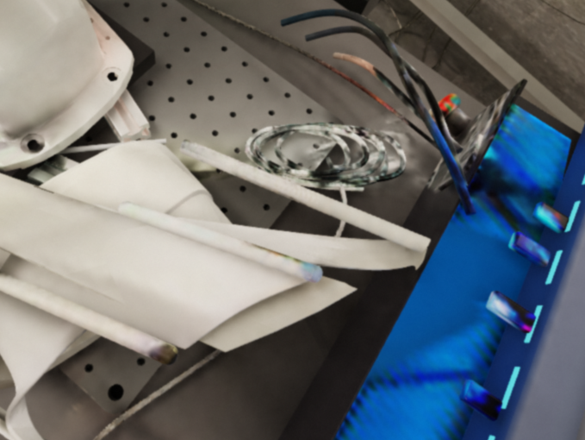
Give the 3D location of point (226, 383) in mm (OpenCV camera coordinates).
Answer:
(-51, 122, 317)

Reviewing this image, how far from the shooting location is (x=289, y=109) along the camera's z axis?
38.3 centimetres

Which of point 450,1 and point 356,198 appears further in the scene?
point 450,1

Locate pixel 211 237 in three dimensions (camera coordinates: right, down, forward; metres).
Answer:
(-0.045, 0.010, 0.223)

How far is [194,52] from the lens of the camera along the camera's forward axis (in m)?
0.38

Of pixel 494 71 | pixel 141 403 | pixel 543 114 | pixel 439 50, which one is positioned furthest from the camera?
pixel 439 50

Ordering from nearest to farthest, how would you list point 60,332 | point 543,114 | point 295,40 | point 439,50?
point 60,332, point 543,114, point 295,40, point 439,50

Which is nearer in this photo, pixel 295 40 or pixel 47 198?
pixel 47 198

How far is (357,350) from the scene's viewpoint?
289 millimetres

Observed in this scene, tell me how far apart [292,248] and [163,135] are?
173 millimetres

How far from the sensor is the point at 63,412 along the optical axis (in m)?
0.28

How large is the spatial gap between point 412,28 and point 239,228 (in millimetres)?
1477

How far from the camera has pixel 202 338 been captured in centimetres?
21.9

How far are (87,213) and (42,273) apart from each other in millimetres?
38

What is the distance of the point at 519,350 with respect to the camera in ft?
0.84

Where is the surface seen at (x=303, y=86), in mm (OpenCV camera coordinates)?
(10, -132, 409)

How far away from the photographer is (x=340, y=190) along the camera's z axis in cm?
36.2

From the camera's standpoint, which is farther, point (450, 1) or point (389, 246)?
point (450, 1)

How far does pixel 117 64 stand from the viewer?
0.31m

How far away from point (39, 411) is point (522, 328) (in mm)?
313

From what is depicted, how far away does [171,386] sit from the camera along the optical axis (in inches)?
11.52

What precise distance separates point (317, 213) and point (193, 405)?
0.18 metres
